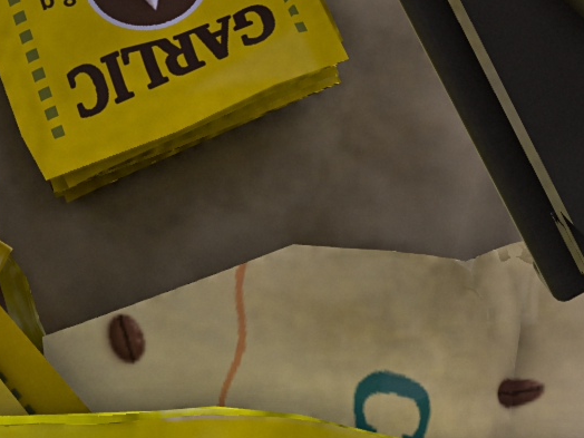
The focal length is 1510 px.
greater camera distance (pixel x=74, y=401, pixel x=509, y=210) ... Pixel x=74, y=401.
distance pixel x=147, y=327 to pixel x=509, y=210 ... 12 centimeters.
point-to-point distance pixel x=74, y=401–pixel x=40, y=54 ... 7 centimeters.
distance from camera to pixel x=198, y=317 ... 29 centimeters.
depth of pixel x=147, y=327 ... 29 centimeters.
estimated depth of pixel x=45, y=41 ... 30 centimeters.
